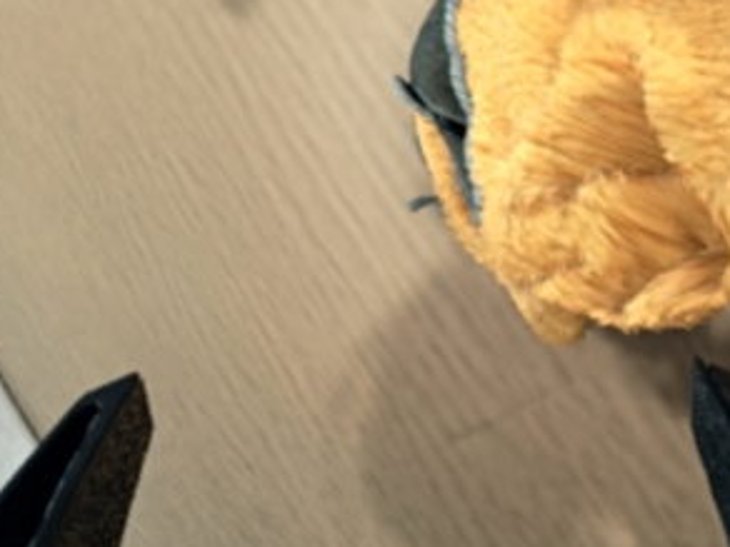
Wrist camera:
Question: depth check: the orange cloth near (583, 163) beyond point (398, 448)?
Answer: no

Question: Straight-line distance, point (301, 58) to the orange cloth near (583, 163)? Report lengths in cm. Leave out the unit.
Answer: 13.3

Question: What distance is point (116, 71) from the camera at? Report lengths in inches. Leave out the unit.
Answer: 13.9

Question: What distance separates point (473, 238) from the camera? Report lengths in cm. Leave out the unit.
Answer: 24.3

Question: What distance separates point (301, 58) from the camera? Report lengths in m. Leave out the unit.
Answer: 0.283

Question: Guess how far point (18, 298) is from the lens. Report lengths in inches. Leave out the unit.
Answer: 20.2

